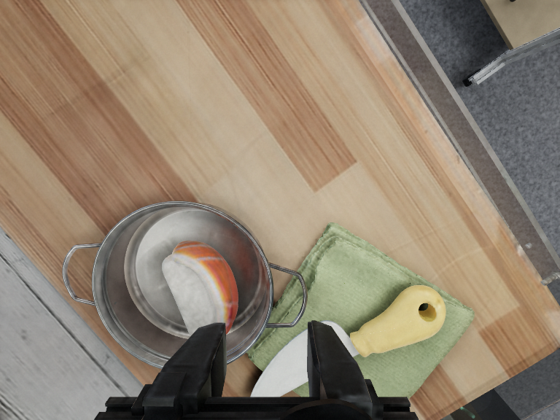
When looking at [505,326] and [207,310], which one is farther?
[505,326]

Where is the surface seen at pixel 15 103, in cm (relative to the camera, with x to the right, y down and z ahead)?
(-15.5, -6.2, 18.8)

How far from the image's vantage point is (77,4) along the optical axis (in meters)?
0.177

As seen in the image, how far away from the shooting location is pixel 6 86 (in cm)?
18.6

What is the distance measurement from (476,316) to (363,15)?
0.192m

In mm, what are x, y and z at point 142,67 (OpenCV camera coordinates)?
(-78, -81, 182)

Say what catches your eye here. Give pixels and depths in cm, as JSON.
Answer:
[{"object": "knife", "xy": [384, 331], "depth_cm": 18.2}]

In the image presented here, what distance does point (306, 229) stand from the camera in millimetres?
196

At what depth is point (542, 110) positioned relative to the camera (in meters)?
0.746

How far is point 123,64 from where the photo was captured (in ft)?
0.598

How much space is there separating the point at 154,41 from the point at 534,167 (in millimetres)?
901

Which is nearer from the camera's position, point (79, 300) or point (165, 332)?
point (79, 300)

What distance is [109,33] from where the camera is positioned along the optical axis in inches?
7.07

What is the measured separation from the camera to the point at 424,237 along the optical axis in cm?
19.5

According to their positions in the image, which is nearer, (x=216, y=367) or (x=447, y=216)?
(x=216, y=367)

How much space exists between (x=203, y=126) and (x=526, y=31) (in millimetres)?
765

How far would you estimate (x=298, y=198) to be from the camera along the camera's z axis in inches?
7.59

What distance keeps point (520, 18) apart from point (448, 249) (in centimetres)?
70.3
